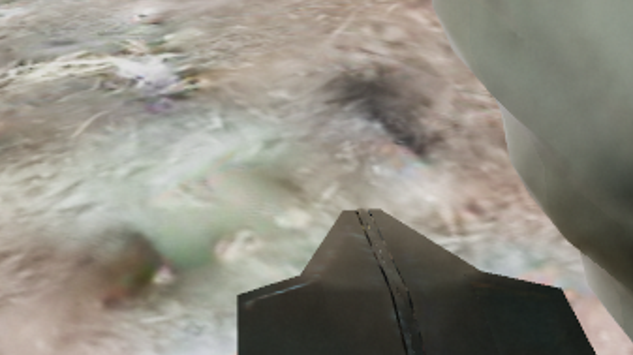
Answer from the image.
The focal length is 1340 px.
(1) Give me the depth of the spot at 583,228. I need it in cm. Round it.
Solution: 14
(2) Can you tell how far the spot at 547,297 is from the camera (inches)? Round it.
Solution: 4
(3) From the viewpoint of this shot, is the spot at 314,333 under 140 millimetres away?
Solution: Yes
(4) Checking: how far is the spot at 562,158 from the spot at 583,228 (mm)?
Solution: 12
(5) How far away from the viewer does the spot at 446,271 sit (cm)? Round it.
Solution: 10
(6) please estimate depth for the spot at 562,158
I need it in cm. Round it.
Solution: 13
